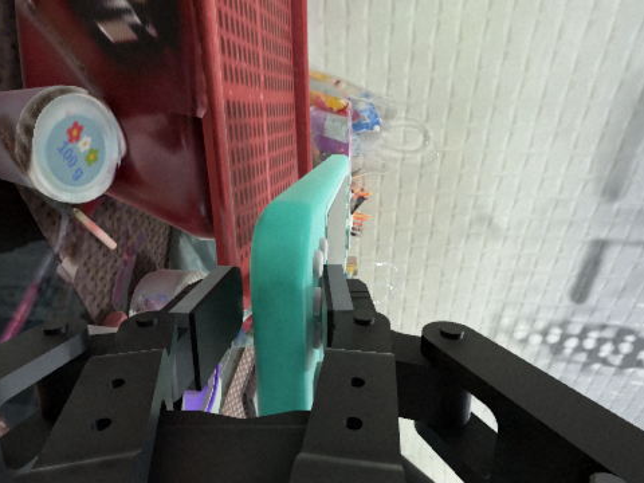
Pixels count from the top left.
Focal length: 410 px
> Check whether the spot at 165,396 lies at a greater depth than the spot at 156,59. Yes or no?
No.
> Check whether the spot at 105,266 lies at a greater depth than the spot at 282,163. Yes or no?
No.
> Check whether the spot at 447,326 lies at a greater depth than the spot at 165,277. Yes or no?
No.
